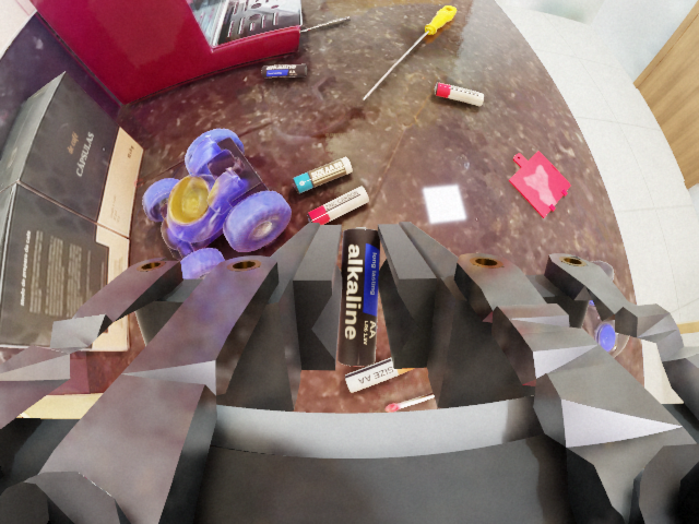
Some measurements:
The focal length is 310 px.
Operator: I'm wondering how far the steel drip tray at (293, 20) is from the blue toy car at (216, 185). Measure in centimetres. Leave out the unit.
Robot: 23.6
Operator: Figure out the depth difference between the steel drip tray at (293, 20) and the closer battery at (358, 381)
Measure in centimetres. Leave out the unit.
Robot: 6.5
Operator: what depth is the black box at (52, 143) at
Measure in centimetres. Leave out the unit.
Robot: 14.9
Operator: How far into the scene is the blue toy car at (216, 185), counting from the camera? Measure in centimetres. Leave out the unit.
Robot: 18.7
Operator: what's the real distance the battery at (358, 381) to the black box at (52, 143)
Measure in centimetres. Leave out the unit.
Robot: 30.1
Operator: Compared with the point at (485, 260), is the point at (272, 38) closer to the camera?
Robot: no
